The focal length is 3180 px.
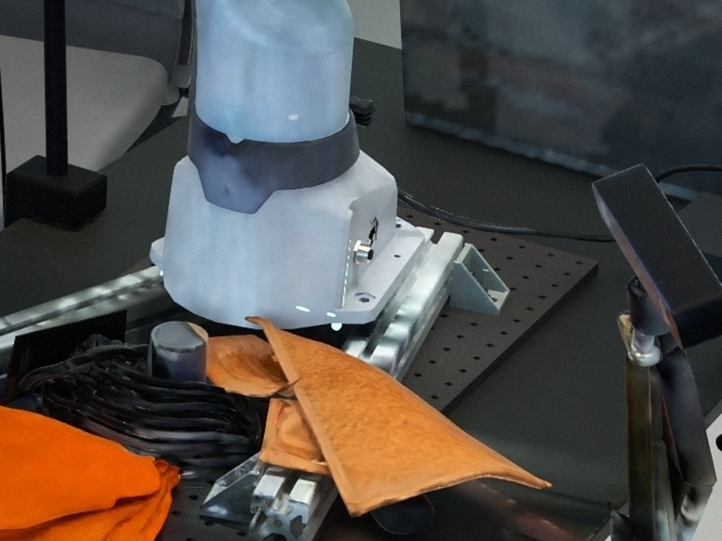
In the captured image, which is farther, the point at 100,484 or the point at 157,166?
the point at 157,166

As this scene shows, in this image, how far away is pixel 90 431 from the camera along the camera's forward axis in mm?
2254

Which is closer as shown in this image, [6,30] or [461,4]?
[461,4]

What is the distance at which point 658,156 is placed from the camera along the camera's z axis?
2714 mm

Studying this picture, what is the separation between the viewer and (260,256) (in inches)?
89.57

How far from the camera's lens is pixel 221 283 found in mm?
2288

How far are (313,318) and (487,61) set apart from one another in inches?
20.30

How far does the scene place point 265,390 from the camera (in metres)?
2.206

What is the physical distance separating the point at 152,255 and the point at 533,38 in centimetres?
48.3

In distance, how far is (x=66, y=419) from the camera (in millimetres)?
2234

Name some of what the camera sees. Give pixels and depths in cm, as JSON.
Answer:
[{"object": "laptop", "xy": [502, 47], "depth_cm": 272.7}, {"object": "coiled black cable", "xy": [233, 435], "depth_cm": 220.9}, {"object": "orange cloth", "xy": [14, 463], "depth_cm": 217.0}, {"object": "large orange towel", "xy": [331, 423], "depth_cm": 216.8}]

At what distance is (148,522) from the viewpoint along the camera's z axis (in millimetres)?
2139

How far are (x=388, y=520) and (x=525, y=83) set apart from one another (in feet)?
2.241

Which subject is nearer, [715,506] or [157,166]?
[157,166]

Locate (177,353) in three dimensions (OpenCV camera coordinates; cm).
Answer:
(-12.8, 5.8, 222.7)

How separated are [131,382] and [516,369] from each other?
34.2 cm

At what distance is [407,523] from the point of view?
215.8 centimetres

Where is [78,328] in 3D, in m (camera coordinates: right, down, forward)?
(-0.201, 0.041, 2.272)
